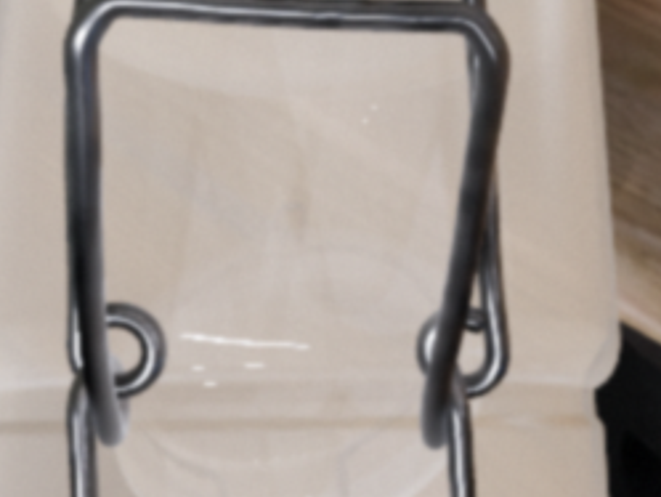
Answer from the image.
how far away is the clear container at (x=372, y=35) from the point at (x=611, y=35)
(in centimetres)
24.2

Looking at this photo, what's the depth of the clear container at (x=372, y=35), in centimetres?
7.7

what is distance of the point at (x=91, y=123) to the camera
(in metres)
0.045

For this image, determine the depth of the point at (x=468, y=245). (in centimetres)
5.0

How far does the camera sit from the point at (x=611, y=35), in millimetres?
293

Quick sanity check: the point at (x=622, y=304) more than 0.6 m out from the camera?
no

